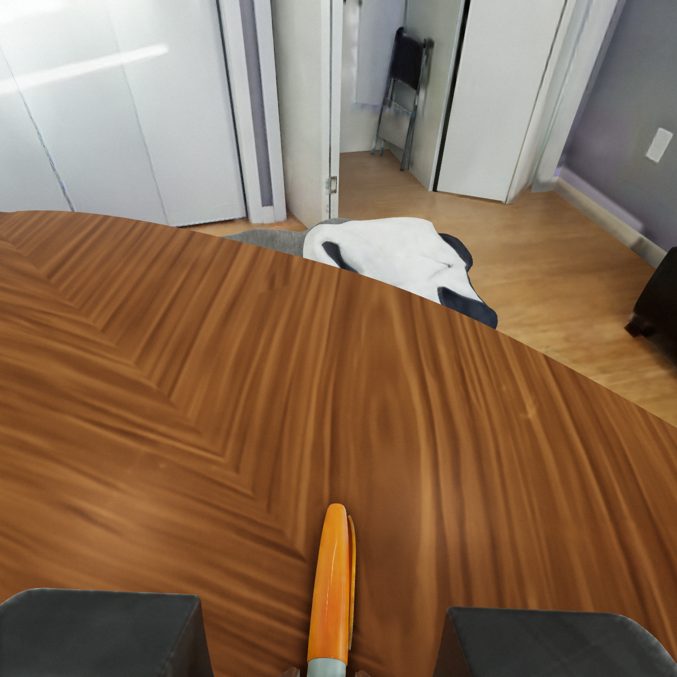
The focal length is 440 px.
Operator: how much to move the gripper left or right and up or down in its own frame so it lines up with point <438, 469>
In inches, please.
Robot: The in-plane displacement from the gripper axis to point <438, 469> amounts to 1.8 inches right and 1.2 inches up.
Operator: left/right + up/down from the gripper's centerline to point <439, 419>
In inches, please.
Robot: For the TCP to aim directly at point <439, 419>, the required in-plane correction is 2.0 inches right and 1.8 inches up.
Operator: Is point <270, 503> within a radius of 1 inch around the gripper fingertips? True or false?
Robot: False.
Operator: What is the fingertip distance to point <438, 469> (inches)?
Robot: Distance from the fingertips to point <438, 469>: 3.5 inches.
